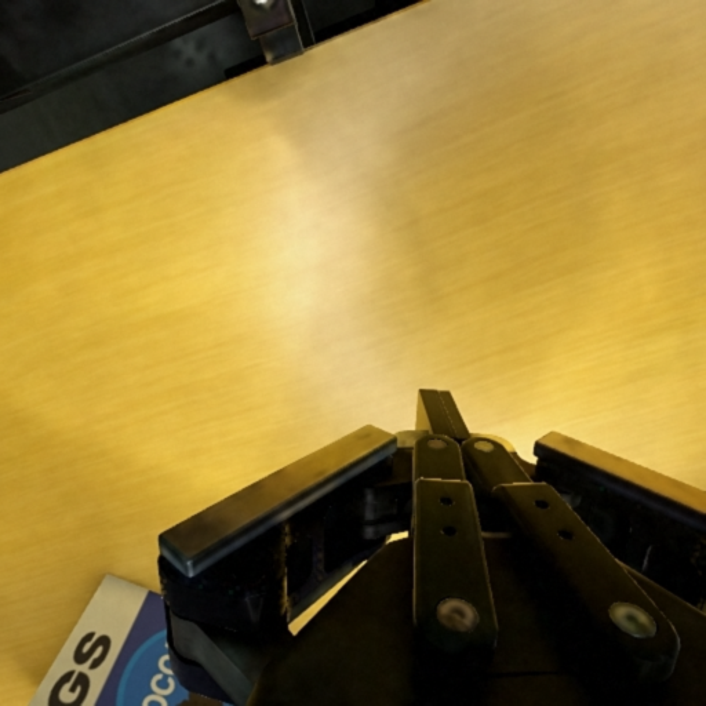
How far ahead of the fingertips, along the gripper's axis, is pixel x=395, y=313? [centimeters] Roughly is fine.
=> Roughly 9 cm ahead of the tips.
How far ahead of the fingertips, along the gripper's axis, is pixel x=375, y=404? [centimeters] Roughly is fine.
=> Roughly 9 cm ahead of the tips.
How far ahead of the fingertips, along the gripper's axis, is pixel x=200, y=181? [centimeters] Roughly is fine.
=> Roughly 8 cm ahead of the tips.
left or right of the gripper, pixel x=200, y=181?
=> For pixel x=200, y=181, it's left.
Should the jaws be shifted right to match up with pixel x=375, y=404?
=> No
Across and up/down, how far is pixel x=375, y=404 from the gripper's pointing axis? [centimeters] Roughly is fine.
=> The gripper should go 2 cm left and 4 cm down.
